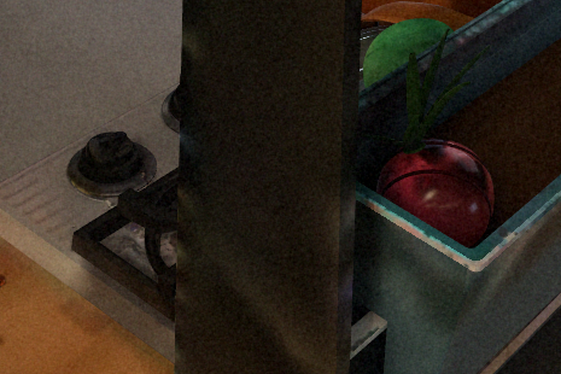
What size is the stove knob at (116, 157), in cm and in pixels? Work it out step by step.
Physical size ≈ 3.5 cm
Endpoints: (79, 157), (142, 157)
Size in pixels = 142 - 79 = 63 px
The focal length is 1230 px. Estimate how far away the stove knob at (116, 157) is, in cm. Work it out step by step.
Distance = focal length × physical size / size in pixels = 1230 × 3.5 / 63 = 68.3 cm
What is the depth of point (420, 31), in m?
0.705
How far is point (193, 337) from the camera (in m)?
0.542
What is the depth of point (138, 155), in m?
0.711
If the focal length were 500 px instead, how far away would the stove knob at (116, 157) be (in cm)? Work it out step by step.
Distance = focal length × physical size / size in pixels = 500 × 3.5 / 63 = 27.8 cm
